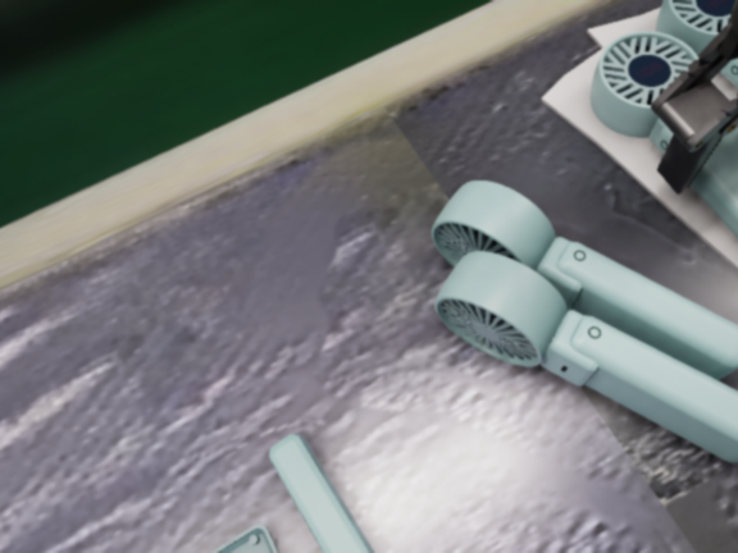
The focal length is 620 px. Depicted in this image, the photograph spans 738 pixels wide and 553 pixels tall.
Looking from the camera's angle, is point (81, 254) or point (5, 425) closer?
point (5, 425)

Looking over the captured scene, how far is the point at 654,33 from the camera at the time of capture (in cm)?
40.8

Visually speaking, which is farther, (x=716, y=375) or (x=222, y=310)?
(x=222, y=310)

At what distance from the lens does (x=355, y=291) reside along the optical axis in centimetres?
39.5

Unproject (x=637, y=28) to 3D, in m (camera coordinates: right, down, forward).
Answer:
(0.203, -0.188, 0.457)

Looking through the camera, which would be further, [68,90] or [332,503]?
[68,90]

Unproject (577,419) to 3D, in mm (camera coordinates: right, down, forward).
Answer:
(116, 80, 338)

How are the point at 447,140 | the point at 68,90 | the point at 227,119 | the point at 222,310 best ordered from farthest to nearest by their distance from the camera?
the point at 68,90, the point at 227,119, the point at 447,140, the point at 222,310

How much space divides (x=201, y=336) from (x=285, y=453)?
104mm

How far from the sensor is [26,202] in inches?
18.73

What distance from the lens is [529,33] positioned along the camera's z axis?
18.53 inches

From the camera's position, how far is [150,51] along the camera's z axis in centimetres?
53.4

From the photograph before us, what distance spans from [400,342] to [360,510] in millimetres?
98

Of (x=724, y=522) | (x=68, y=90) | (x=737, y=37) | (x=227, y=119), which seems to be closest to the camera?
(x=737, y=37)

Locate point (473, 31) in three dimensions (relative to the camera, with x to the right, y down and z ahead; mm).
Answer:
(82, -192, 478)

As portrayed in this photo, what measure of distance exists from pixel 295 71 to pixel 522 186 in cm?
21.2

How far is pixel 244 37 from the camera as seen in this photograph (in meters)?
0.53

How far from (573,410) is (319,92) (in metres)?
0.29

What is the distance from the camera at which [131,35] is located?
54.8cm

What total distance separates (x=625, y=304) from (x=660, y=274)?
72mm

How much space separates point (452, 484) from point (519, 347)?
8.3cm

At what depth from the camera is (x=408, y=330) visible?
0.38 m

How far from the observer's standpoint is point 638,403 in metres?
0.31
